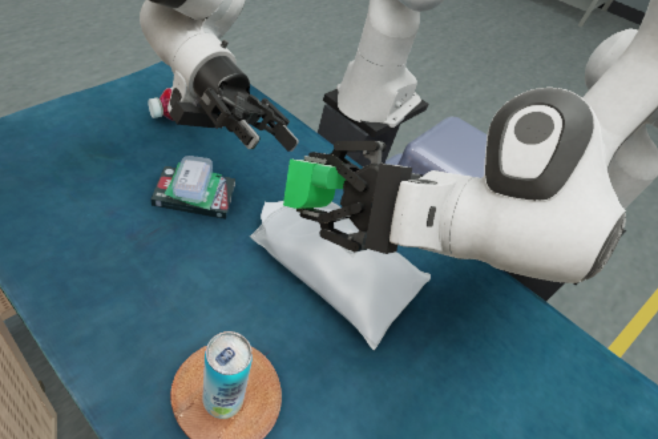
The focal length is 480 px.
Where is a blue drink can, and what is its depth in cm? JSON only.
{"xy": [226, 369], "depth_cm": 55.6}
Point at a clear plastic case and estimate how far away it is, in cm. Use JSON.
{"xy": [189, 177], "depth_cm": 88.3}
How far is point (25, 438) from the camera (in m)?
1.005
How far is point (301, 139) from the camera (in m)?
1.087
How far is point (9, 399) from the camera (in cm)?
92.6
